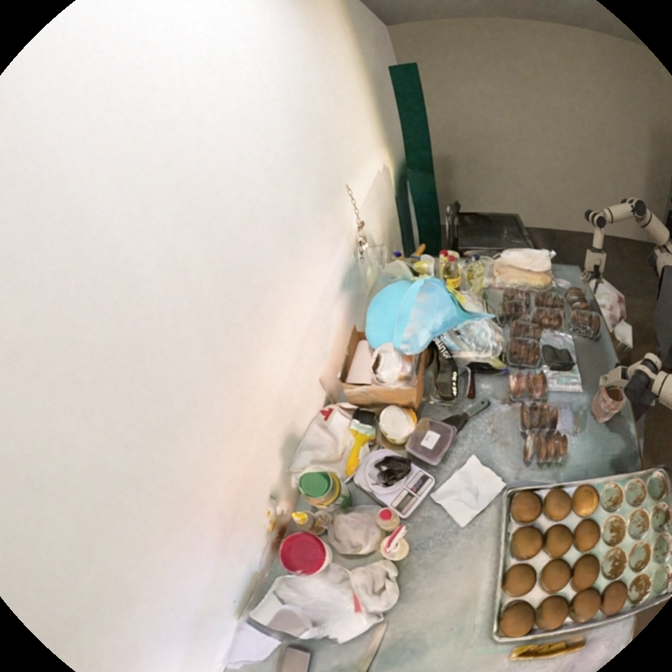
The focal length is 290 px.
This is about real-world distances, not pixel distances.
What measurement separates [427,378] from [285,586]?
0.883 metres

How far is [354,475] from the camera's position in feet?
2.956

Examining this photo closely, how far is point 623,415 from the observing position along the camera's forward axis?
68.5 cm

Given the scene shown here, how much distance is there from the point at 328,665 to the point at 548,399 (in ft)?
3.758

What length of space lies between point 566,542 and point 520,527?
16.0 cm

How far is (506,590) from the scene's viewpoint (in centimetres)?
46.9

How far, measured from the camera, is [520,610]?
0.402 m

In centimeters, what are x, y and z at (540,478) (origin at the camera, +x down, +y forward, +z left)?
(45.1, 69.1, -64.6)

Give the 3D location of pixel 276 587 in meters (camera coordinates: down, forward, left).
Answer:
(0.719, 0.608, 0.170)

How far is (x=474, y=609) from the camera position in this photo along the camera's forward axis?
486mm

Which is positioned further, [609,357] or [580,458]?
[609,357]

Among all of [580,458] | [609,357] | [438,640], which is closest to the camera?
[438,640]

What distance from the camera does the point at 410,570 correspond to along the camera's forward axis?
631 millimetres

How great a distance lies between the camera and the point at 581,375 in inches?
34.14

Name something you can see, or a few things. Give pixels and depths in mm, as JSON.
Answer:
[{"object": "metal baking tray", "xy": [621, 490], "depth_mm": 505}, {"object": "blue plastic bag", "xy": [437, 312], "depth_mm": 826}, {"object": "round brown baked good", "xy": [525, 504], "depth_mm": 622}, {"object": "crumpled white plastic bag", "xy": [301, 611], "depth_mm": 541}, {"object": "green-lidded jar", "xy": [332, 501], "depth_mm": 697}]

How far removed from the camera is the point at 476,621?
0.457m

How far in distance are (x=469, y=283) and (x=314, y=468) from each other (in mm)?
1000

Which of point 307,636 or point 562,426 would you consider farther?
point 562,426
